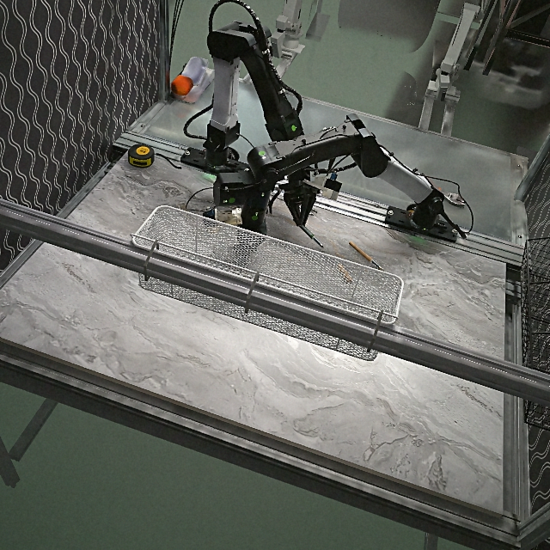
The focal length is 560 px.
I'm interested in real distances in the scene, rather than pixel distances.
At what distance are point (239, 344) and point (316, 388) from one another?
189mm

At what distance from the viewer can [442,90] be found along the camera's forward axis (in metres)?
1.87

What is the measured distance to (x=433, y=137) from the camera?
1891mm

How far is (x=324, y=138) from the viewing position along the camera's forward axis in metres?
1.21

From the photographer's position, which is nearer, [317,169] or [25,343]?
[25,343]

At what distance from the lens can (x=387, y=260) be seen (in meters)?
1.44

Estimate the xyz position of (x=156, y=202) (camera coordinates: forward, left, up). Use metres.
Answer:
(1.474, 0.311, 0.191)

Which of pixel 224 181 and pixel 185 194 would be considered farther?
pixel 185 194

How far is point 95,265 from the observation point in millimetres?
1293

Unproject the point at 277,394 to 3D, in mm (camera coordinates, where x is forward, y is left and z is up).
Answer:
(1124, -4, -241)

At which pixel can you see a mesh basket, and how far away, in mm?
(394, 310), 803 mm

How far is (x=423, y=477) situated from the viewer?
104.5cm

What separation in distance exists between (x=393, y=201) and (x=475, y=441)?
0.74 m

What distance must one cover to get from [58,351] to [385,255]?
2.683 feet

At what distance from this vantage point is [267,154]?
1197 millimetres

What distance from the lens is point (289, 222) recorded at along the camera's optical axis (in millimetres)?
1494

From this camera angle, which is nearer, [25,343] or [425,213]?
[25,343]

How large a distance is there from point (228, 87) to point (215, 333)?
62.4 cm

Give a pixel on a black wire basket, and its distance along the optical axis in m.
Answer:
[527, 410], 0.808 m
